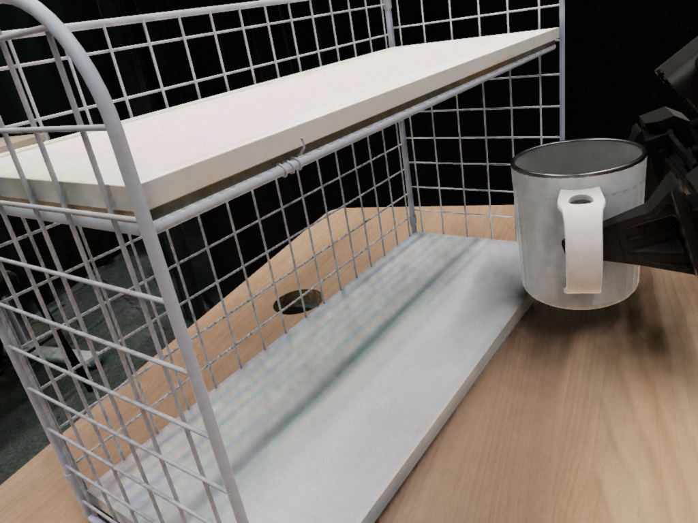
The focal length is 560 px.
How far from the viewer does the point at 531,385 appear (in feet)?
1.188

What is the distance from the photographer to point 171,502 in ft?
0.755

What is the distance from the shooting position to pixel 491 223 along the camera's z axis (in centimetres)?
53.8

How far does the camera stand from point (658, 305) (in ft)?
1.379

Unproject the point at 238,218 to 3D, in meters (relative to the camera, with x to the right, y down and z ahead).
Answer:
(-0.415, -0.159, 2.087)

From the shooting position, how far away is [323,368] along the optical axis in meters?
0.390

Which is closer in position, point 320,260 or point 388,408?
point 388,408

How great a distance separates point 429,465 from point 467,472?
22 millimetres

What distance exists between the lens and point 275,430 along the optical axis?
1.108ft

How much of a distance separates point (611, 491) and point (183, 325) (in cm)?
23.3

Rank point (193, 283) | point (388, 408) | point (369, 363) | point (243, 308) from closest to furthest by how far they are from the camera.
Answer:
point (388, 408) → point (369, 363) → point (243, 308) → point (193, 283)

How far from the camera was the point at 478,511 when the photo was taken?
281 millimetres

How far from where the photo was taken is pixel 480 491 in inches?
11.50

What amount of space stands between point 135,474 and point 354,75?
26.8 cm

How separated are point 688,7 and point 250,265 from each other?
1594 mm

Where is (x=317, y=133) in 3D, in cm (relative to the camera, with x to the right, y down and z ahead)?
(-1.2, -4.9, 21.5)

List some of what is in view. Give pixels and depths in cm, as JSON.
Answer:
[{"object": "wire rack", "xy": [291, 411], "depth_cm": 35.2}, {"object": "white mug", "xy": [600, 182], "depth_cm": 33.9}]

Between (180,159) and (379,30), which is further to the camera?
(379,30)
